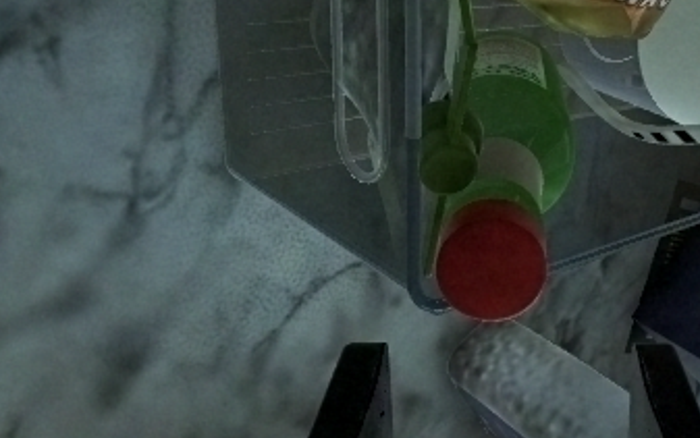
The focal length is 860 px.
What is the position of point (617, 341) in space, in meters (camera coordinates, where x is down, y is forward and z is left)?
(0.069, 0.470, -0.150)

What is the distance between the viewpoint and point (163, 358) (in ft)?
1.10

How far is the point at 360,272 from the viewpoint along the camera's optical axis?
1.203 feet

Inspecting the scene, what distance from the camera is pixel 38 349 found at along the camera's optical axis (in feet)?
1.02

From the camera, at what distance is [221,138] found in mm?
318

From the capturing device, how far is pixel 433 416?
1.354 ft

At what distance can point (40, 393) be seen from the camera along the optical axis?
31.6cm

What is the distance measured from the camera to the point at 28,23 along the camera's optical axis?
0.909ft

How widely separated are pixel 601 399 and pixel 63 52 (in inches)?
9.13

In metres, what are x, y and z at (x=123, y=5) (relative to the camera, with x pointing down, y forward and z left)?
(-0.069, 0.288, 0.071)

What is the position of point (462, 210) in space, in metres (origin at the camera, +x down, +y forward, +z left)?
(-0.002, 0.194, -0.026)

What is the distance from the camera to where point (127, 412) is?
33.4 cm

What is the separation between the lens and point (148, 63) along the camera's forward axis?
298mm
